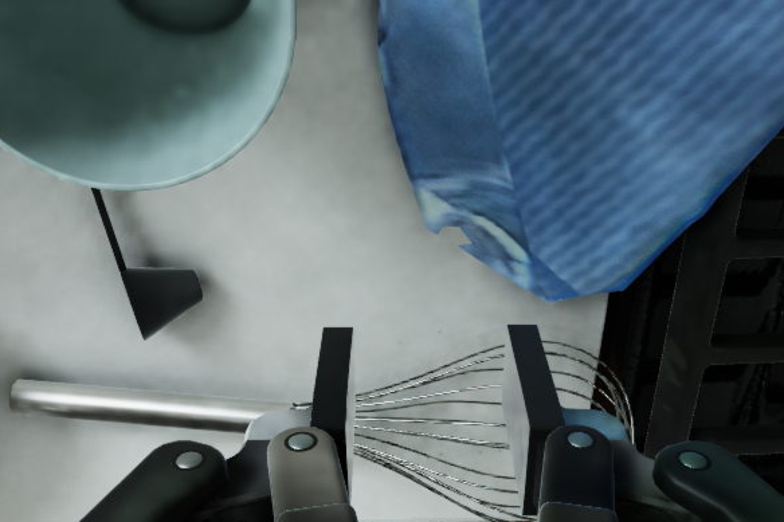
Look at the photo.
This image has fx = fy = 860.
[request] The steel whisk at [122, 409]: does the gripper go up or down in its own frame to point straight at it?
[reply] down
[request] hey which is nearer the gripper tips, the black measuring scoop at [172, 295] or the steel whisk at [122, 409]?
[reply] black measuring scoop
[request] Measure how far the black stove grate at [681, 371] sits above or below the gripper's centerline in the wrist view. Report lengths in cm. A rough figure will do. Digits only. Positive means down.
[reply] 10
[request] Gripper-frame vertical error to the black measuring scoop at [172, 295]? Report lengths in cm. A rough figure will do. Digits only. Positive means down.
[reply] 6
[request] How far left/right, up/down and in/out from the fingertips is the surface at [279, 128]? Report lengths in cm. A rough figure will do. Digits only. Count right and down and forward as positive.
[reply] -5, 0, 17
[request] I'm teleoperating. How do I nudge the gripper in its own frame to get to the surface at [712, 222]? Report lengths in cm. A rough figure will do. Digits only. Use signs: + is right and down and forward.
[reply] 12, 3, 15
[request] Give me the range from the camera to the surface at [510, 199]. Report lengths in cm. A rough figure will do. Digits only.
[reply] 36
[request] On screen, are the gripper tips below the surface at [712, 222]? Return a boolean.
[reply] True
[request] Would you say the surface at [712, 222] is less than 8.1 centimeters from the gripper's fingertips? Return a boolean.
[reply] False
